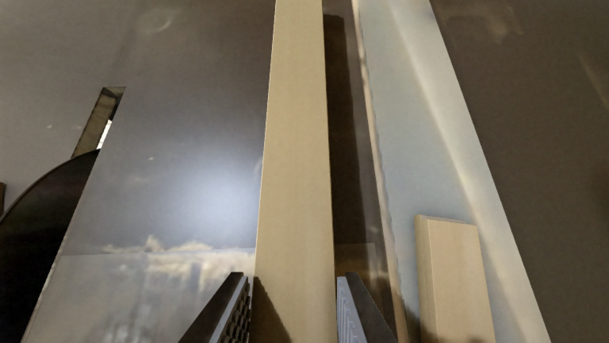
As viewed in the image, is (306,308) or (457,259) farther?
(457,259)

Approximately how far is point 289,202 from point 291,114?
47 mm

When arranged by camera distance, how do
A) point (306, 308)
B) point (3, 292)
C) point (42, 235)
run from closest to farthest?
point (306, 308) < point (3, 292) < point (42, 235)

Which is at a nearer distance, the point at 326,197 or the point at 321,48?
the point at 326,197

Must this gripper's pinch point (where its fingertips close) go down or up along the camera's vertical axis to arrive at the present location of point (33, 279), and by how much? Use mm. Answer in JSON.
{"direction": "down", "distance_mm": 38}

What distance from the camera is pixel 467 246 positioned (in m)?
0.126

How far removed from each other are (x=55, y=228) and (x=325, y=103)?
0.257 m

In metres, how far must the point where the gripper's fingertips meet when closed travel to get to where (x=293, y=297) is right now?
0.003

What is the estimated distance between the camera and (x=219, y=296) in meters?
0.059

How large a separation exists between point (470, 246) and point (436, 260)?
26 millimetres

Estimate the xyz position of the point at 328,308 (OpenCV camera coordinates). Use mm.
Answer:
(9, 52, 72)

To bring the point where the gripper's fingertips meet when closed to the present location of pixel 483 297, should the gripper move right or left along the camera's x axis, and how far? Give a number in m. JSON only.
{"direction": "right", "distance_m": 0.114}

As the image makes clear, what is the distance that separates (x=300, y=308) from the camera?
0.072 meters

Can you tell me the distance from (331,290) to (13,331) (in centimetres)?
25.4

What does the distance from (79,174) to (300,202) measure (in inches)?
9.52

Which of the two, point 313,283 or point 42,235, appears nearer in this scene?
point 313,283

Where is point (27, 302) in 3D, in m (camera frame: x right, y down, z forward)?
(-0.222, 0.104, 0.151)

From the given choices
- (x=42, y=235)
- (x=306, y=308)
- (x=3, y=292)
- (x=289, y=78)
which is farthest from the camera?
(x=42, y=235)

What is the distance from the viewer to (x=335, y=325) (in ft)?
0.231

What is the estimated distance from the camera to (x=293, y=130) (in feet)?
0.322

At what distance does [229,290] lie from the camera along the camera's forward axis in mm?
62

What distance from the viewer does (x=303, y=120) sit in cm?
10.0

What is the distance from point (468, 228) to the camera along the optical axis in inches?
5.10

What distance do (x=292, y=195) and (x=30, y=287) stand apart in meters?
0.240

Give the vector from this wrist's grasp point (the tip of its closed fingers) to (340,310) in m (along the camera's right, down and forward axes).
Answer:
(0.016, -0.003, -0.006)

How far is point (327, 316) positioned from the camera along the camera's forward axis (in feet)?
0.233

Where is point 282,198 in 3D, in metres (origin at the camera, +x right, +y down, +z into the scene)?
(-0.010, 0.013, 0.086)
